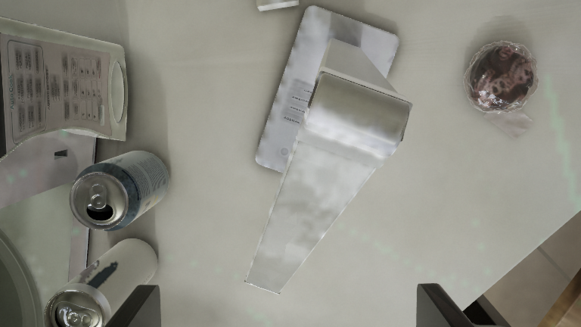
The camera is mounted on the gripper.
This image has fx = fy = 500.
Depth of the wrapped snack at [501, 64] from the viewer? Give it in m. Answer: 0.502
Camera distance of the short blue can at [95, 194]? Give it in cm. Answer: 45.2
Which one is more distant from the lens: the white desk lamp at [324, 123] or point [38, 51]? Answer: point [38, 51]
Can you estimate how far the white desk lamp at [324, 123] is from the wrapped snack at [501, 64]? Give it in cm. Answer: 39.6
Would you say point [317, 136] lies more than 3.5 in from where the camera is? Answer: Yes
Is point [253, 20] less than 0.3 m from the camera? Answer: No
